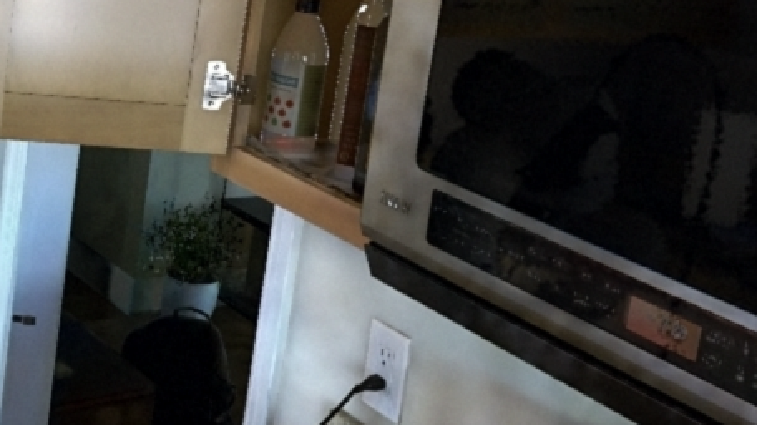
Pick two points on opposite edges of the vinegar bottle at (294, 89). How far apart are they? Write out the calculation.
Real size ≈ 16.8 cm
Opposite edges: (286, 152), (306, 13)
Apparent size = √((306 − 286)² + (152 − 13)²) = 140 px
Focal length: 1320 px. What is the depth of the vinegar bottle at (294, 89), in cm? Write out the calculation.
Distance = focal length × real size / apparent size = 1320 × 16.8 / 140 = 158.4 cm
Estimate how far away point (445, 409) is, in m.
1.715
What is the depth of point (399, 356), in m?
1.780
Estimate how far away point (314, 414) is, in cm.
194.1
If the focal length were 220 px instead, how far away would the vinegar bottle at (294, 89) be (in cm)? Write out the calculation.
Distance = focal length × real size / apparent size = 220 × 16.8 / 140 = 26.4 cm
